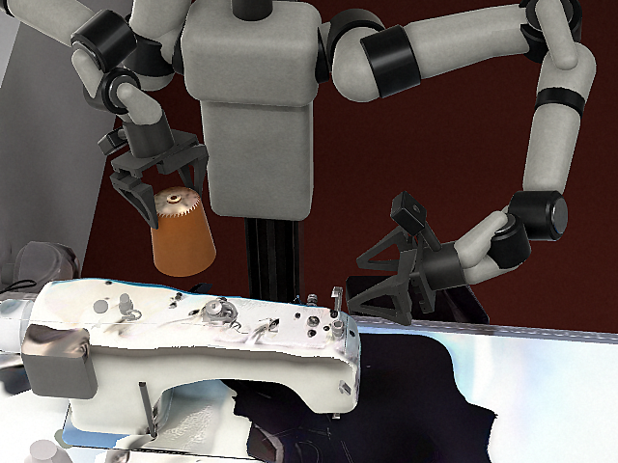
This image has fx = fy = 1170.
What's the distance from my viewpoint to the surface at <284, 287> in feet? Leave out the unit. Answer: 7.5
Can you tell if the brown thread cone at <186, 239> is more than 2 ft away from the camera? Answer: Yes.
Roughly how far is the surface at <418, 237> from the brown thread cone at <186, 239> in the actual scene in feet? Leave out the unit. Answer: 1.0
Checking: how far is the surface at <531, 26> from my camera right now in feet? Leave out the unit. Answer: 5.1
What is the direct line distance between the surface at <186, 19> and the surface at <284, 287> in feet? Leave out the unit. Answer: 2.4
Please tell me the depth of the surface at <388, 41> as seen from the camera. [feet] Leave out the unit. Answer: 5.2
please estimate depth for the surface at <186, 19>
[feet] Leave out the unit. Answer: 5.6
